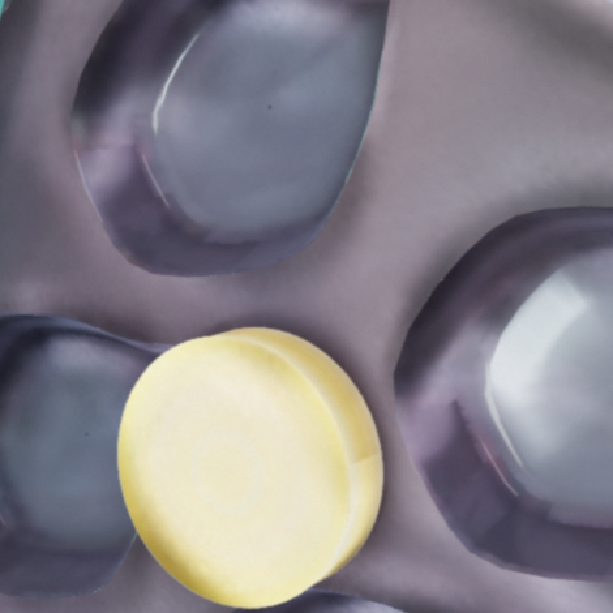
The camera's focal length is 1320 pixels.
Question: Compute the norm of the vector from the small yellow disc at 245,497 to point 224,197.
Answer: approx. 7.4 centimeters

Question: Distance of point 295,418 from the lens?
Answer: approx. 26.3 centimeters

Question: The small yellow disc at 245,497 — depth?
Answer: approx. 27.1 centimeters

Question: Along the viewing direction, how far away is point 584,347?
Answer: approx. 27.3 centimeters

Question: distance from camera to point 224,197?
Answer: approx. 30.8 centimeters

